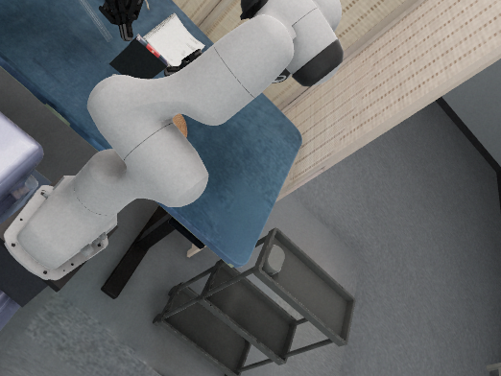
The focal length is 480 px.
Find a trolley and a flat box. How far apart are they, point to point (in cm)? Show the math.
Trolley: pixel (235, 297), depth ≈ 178.6 cm
Flat box: pixel (150, 60), depth ≈ 120.7 cm
Gap across the image ≈ 74.1 cm
Depth gap = 178.6 - 120.7 = 57.9 cm
Distance = √(gap across the image² + depth gap²) = √(74.1² + 57.9²) = 94.0 cm
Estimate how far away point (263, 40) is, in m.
0.740
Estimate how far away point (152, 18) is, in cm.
155.1
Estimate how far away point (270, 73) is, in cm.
76.7
